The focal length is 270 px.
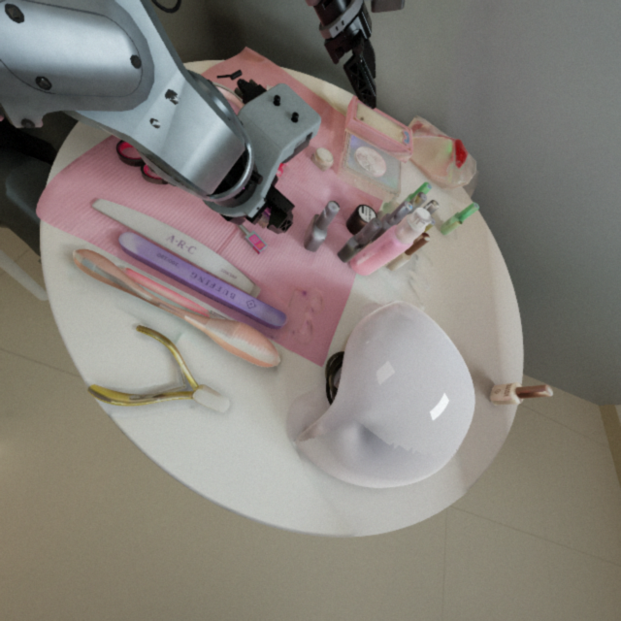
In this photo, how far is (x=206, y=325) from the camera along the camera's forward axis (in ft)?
0.85

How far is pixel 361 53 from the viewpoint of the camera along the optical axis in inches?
14.57

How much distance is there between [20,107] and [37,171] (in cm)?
34.8

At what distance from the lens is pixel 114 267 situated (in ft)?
0.81

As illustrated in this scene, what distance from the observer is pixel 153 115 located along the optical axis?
0.13m

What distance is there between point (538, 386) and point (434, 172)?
413 millimetres

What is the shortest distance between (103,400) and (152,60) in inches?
8.98

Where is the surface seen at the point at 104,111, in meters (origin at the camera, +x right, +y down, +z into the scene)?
(-0.088, -0.085, 0.116)

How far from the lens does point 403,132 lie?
19.00 inches

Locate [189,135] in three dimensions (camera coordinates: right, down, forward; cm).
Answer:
(-6.2, -9.0, 14.0)

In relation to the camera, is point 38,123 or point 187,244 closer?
point 38,123

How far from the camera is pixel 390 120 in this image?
0.48 meters

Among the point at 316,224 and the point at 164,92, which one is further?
the point at 316,224

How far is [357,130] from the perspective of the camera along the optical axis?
1.472 feet

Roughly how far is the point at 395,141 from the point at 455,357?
1.291 ft

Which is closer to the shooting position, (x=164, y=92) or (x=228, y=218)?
(x=164, y=92)

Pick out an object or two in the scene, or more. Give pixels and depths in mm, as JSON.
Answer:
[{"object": "gold cuticle nippers", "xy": [214, 399], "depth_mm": 248}, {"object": "pink bottle", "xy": [383, 245], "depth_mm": 329}, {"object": "white nail file", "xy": [179, 245], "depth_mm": 292}, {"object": "pink box", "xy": [401, 145], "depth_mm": 465}, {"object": "white nail lamp", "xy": [428, 388], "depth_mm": 221}, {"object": "peach brush", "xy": [260, 349], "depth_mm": 260}]

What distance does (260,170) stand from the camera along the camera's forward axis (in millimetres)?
225
